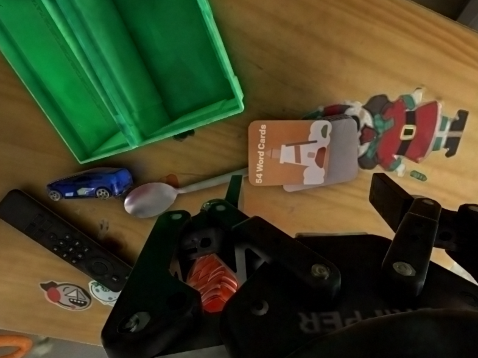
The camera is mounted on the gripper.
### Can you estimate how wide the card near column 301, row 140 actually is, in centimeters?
7.0 cm

